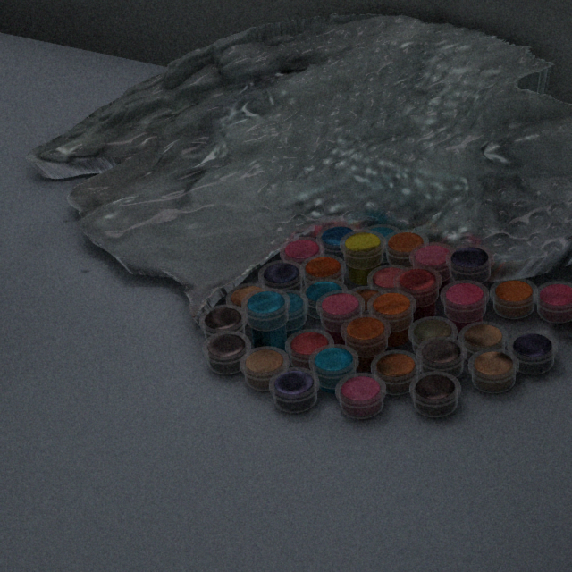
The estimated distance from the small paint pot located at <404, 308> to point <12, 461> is 21.2 cm.
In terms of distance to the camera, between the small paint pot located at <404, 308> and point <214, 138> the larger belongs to point <214, 138>.
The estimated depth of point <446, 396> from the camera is 82.6 cm.
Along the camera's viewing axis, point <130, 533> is 78.3 cm out.
